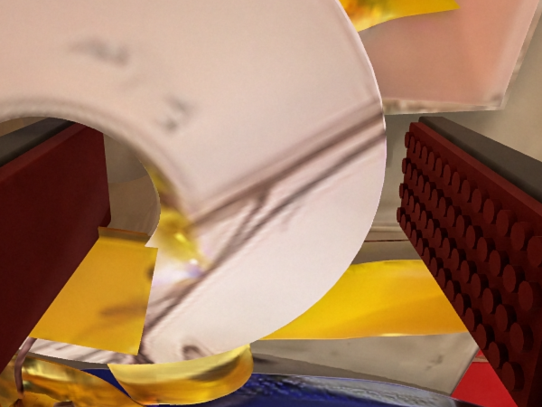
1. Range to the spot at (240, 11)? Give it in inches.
2.8 inches.
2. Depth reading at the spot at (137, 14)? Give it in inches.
2.8 inches.
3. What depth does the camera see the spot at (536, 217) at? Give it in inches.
2.2 inches.
